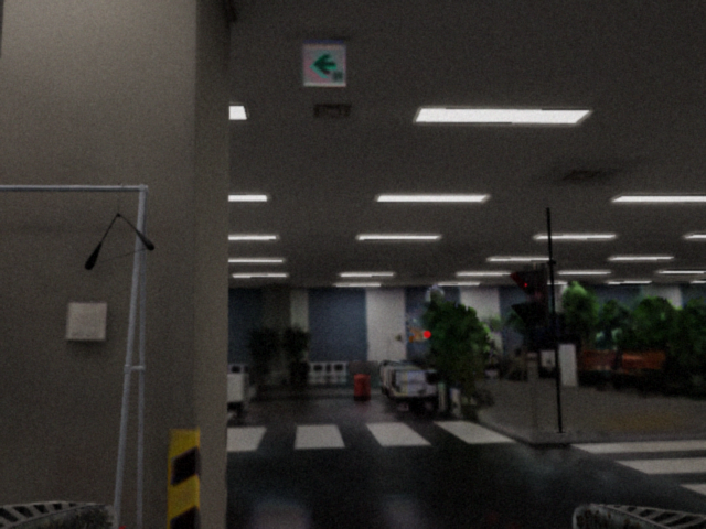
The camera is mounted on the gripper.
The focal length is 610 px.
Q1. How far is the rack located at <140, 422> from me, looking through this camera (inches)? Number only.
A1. 73.7

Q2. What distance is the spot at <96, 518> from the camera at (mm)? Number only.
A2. 117

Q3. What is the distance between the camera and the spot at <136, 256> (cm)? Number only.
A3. 180.5

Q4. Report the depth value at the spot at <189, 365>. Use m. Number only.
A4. 2.022

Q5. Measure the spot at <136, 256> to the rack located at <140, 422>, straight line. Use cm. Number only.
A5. 51.6

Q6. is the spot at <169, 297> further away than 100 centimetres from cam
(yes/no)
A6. yes

